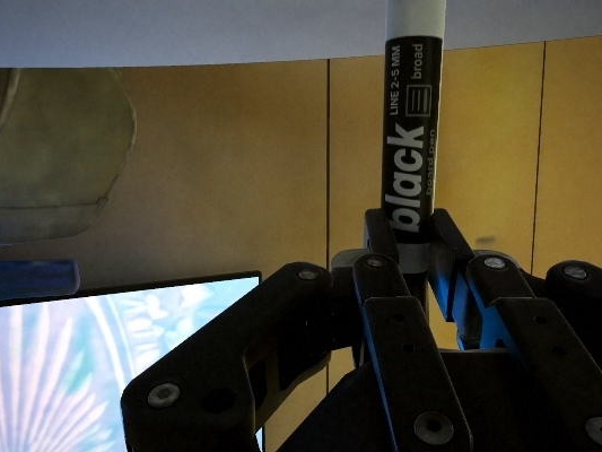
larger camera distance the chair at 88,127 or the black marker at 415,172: The chair
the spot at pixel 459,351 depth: 9.5 cm
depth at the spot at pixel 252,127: 126.3 cm
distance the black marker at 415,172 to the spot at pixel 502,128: 168.3 cm
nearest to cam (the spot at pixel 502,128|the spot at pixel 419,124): The spot at pixel 419,124
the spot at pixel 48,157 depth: 90.4 cm
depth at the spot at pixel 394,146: 15.1 cm
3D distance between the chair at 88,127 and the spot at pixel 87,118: 1.8 cm
